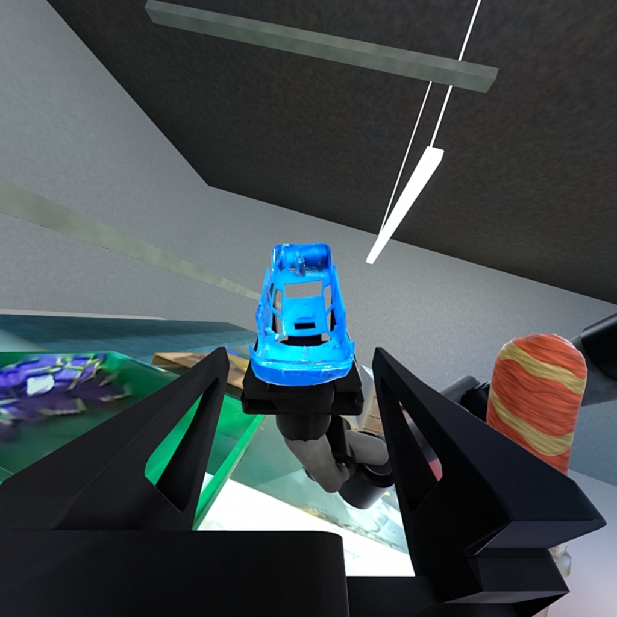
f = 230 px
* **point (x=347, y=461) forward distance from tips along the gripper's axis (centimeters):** 2.0
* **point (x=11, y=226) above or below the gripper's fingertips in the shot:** above
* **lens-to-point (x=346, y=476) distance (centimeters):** 24.4
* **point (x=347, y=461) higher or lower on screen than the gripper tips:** lower
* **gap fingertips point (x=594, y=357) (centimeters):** 36.5
